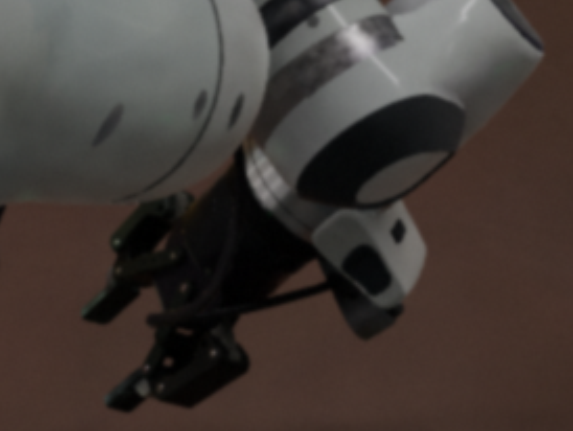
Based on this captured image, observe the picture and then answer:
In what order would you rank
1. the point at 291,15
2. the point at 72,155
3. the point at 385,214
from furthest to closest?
the point at 385,214, the point at 291,15, the point at 72,155

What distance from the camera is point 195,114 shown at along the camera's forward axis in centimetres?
61.5

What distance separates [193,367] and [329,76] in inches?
9.71

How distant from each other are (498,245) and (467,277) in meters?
0.042

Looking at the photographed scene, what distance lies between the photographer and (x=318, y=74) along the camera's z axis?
832 millimetres

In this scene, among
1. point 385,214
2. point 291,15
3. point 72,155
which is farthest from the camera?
point 385,214

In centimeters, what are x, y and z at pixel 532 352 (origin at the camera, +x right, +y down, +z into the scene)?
(18.5, 10.3, 126.8)

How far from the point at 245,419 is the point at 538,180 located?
337mm

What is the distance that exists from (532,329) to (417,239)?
0.298 meters

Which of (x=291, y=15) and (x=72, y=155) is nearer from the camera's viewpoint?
(x=72, y=155)

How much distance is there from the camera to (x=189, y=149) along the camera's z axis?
24.55 inches

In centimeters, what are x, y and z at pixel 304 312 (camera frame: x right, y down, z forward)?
(1.4, 7.4, 127.6)

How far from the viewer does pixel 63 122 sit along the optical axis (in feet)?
1.802

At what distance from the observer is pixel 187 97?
1.966 feet

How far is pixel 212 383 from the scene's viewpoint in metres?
1.011

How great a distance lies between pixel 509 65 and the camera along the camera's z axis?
0.897 meters

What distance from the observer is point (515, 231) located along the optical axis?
4.404 ft

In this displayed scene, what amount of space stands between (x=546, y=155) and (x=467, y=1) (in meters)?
0.529

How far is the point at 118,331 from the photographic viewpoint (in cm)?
125.3

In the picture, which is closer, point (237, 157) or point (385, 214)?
point (237, 157)

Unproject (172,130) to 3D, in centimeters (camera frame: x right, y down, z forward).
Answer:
(-4.1, -3.0, 60.1)

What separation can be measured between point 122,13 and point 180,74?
0.039 m

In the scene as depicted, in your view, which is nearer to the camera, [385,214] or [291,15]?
[291,15]
